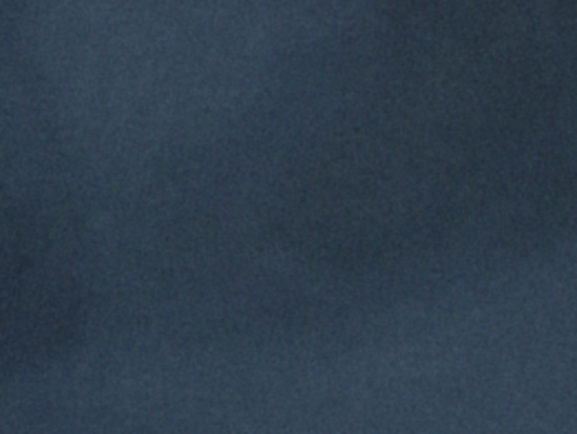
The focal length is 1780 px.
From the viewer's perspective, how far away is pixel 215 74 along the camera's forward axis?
13.2cm

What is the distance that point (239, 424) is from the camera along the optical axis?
0.404 feet

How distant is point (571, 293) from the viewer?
0.127 metres

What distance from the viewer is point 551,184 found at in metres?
0.129

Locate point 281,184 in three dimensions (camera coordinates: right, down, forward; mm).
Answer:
(0, -2, 129)

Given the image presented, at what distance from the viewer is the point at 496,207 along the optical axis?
129 millimetres

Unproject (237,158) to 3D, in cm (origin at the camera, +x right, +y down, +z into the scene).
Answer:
(-0.4, -0.4, 12.9)

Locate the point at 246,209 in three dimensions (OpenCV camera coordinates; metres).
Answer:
(-0.003, -0.001, 0.129)

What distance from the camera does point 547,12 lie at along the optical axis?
5.15 inches

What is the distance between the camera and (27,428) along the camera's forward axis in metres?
0.123

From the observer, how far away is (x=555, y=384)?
4.81 inches

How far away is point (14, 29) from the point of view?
0.135 metres
